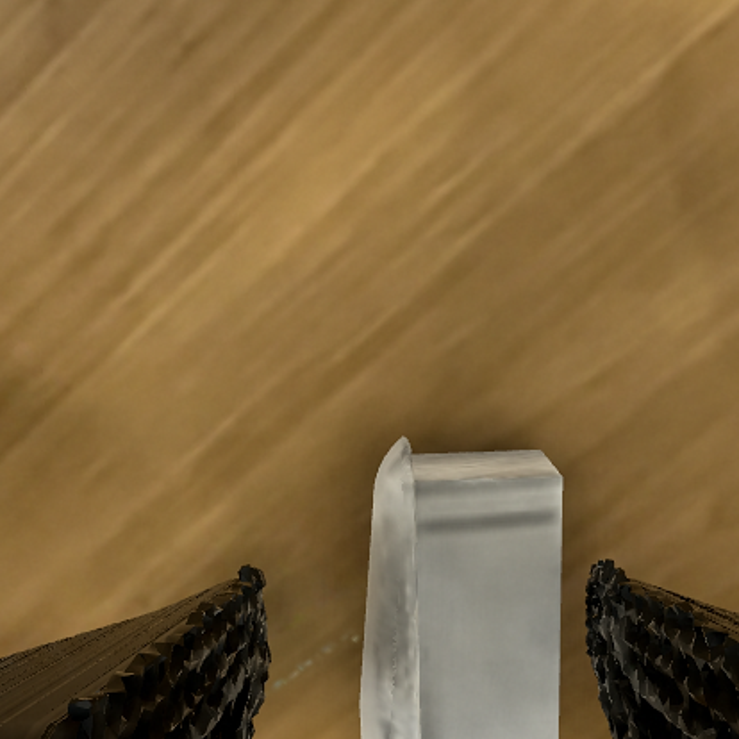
Length of the straight line joining the point at x=402, y=691 and the white battery pack seen at x=491, y=577?
Answer:
2.2 centimetres
Give me the depth of the white battery pack seen at x=491, y=577.
Answer:
13.2 centimetres
Based on this photo, what's the distance between the point at x=614, y=711 and the point at x=509, y=611?
Answer:
2.0 centimetres
Estimate the true distance between the point at x=195, y=698 and the point at x=209, y=668.
Answer:
0.6 centimetres
The point at x=614, y=711 vs the point at x=209, y=668: is the first one farther from the camera?
Answer:
yes
What's the 3D distance the point at x=688, y=614 to the point at x=623, y=670?
Answer:
2.5 centimetres
